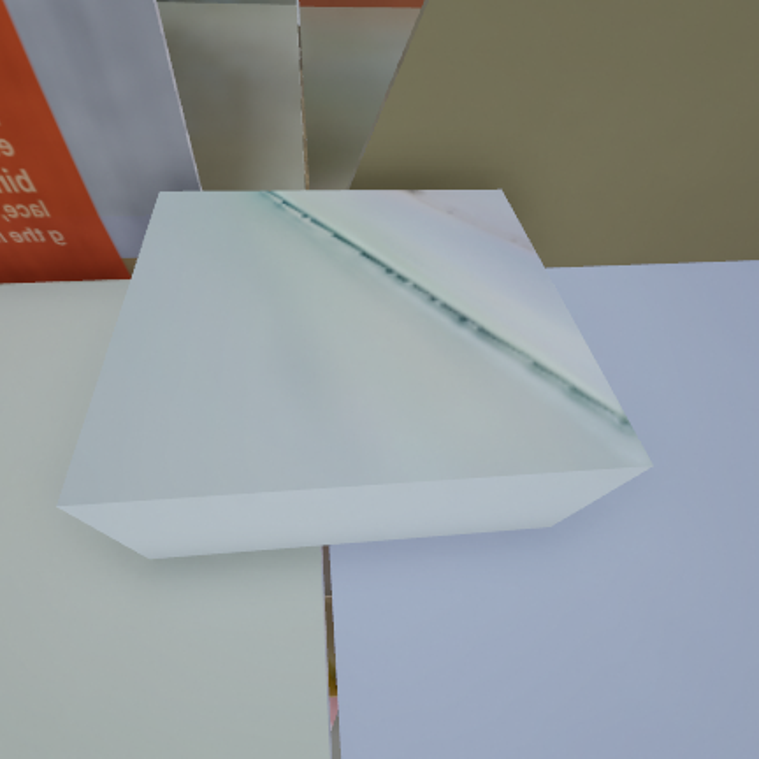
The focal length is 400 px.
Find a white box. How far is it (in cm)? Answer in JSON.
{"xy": [262, 406], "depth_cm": 6.7}
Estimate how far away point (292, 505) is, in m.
0.064
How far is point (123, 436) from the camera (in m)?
0.063
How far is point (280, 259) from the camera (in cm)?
8.9
